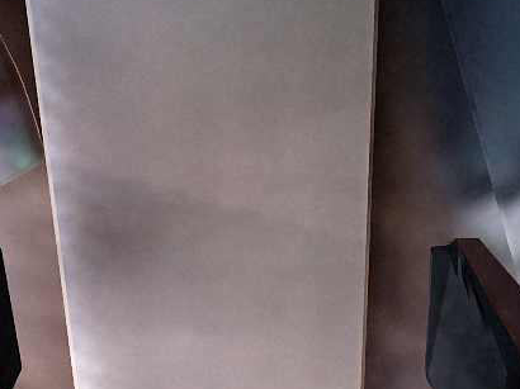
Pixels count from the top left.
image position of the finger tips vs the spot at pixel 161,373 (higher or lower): higher
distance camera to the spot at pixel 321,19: 126 mm
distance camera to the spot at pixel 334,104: 131 mm
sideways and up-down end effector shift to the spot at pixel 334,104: right by 21 mm, up by 29 mm
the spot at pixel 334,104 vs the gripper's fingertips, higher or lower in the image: higher
